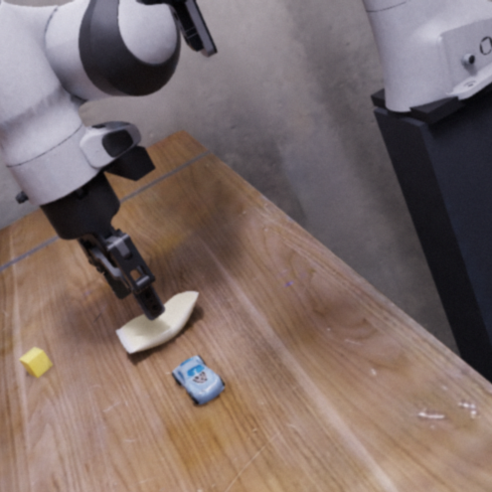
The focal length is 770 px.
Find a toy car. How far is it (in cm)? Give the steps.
Pixel: (203, 386)
Edge pixels: (186, 390), (210, 369)
Size in the image = √((210 − 186)² + (390 − 369)²) = 32 px
Physical size ≈ 3.1 cm
Depth = focal length × physical size ÷ size in the image = 770 × 3.1 ÷ 32 = 74.6 cm
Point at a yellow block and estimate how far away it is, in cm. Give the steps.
Pixel: (33, 359)
Edge pixels: (27, 351), (44, 372)
Size in the image = √((44 − 27)² + (372 − 351)²) = 27 px
Physical size ≈ 3.3 cm
Depth = focal length × physical size ÷ size in the image = 770 × 3.3 ÷ 27 = 94.1 cm
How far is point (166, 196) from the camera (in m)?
1.255
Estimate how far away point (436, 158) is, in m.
1.070
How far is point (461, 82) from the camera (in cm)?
103.9
